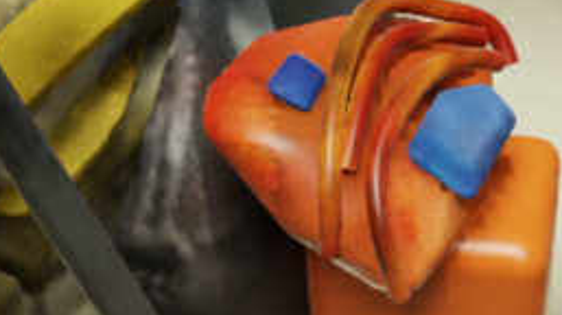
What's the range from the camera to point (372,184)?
about 0.447 m

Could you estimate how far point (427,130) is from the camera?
about 0.464 m

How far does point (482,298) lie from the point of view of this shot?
about 0.489 m

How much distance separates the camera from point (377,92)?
about 0.471 m

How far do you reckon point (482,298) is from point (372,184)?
about 0.064 m

